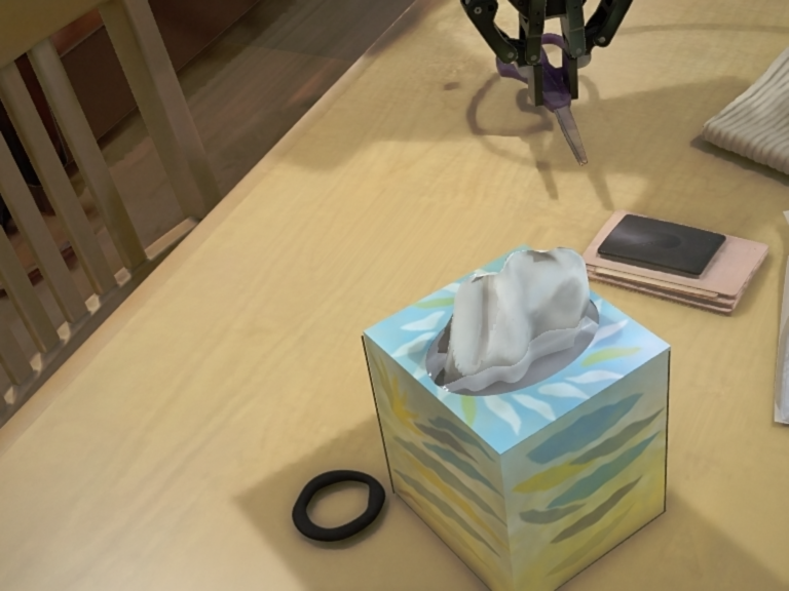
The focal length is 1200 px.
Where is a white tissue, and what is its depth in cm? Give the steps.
Position in the image: (481, 338)
Edges: (437, 350), (586, 269)
Apparent size = √((586 − 437)² + (350 − 269)²) = 170 px
Actual size ≈ 8.4 cm
Distance = focal length × actual size ÷ apparent size = 1200 × 8.4 ÷ 170 = 59.3 cm
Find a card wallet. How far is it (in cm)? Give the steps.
Position in the image: (664, 269)
Edges: (592, 241), (750, 280)
Apparent size = √((750 − 592)² + (280 − 241)²) = 163 px
Actual size ≈ 11.3 cm
Distance = focal length × actual size ÷ apparent size = 1200 × 11.3 ÷ 163 = 83.2 cm
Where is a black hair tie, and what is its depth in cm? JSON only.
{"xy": [374, 485], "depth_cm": 69.9}
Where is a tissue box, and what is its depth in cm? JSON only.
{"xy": [586, 451], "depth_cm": 58.7}
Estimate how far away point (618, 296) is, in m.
0.811
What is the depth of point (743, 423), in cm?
71.2
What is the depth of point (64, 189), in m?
1.160
